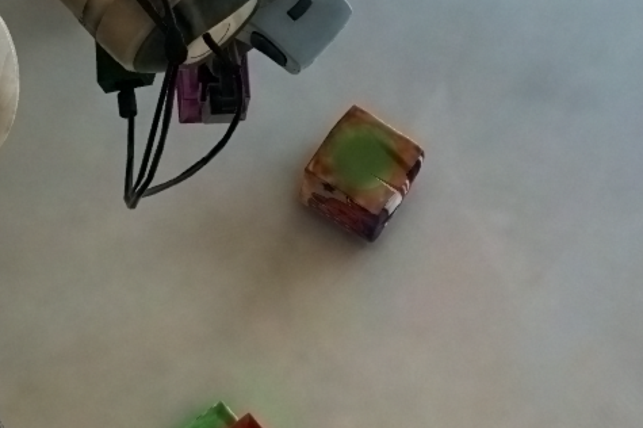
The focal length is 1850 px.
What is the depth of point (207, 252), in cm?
165.4
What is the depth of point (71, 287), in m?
1.639
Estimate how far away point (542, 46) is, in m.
1.733
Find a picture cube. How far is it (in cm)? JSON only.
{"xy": [344, 174], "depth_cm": 159.8}
